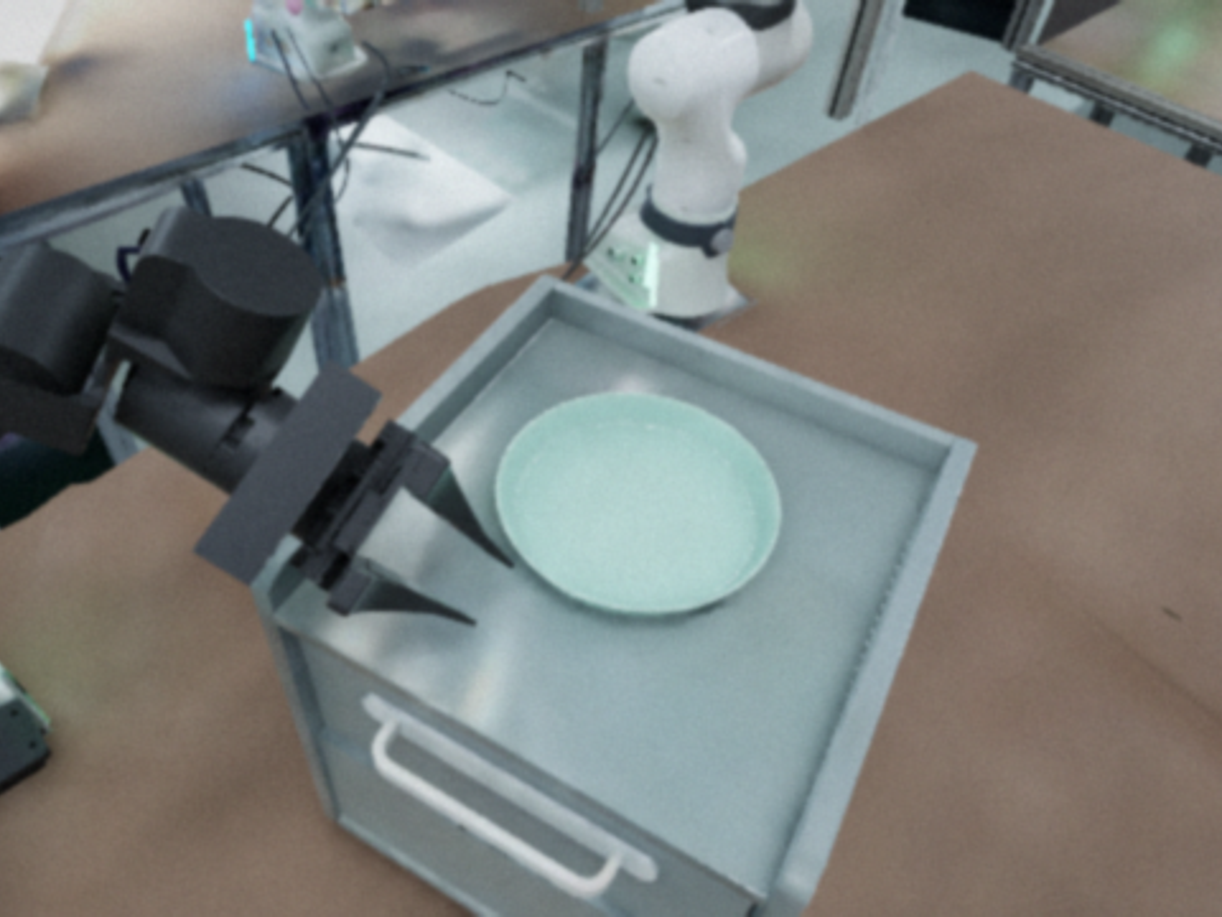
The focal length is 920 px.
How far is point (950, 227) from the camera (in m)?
1.477
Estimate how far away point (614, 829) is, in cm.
52.7
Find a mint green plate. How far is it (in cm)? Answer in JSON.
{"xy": [693, 538], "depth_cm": 60.1}
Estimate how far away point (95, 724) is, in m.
0.843
